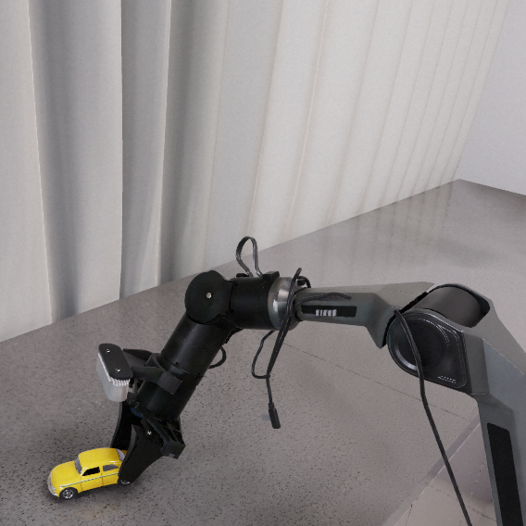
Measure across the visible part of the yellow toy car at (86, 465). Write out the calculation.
Physical size ≈ 4.5 cm
Endpoints: (83, 451), (92, 489)
Apparent size = √((92 - 83)² + (489 - 451)²) = 39 px
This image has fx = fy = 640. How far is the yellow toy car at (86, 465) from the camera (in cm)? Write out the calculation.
Distance = focal length × physical size / apparent size = 640 × 4.5 / 39 = 73.8 cm
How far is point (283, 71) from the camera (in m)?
1.358
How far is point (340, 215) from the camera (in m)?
1.851
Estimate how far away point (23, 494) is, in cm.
73.7
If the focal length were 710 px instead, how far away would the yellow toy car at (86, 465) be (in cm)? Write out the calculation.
Distance = focal length × physical size / apparent size = 710 × 4.5 / 39 = 81.9 cm
